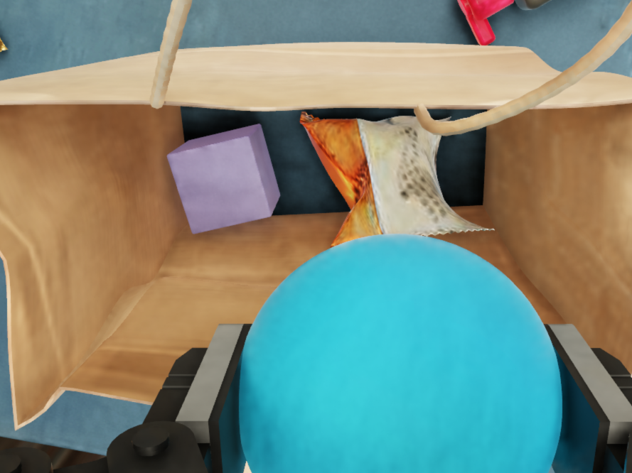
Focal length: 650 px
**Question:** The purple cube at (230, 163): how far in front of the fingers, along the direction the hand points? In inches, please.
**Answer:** I'd say 9.9 inches.

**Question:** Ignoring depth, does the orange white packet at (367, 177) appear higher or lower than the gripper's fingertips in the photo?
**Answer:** In the photo, the orange white packet at (367, 177) appears higher than the gripper's fingertips.

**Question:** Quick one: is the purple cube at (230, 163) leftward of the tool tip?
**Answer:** Yes

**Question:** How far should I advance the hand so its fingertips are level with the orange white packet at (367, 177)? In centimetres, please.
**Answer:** Around 24.9 centimetres forward.

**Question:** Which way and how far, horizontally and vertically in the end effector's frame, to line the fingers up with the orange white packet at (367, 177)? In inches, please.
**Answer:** You'd move 0.1 inches left and 0.7 inches down.

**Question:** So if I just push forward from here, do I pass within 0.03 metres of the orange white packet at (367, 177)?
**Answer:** Yes

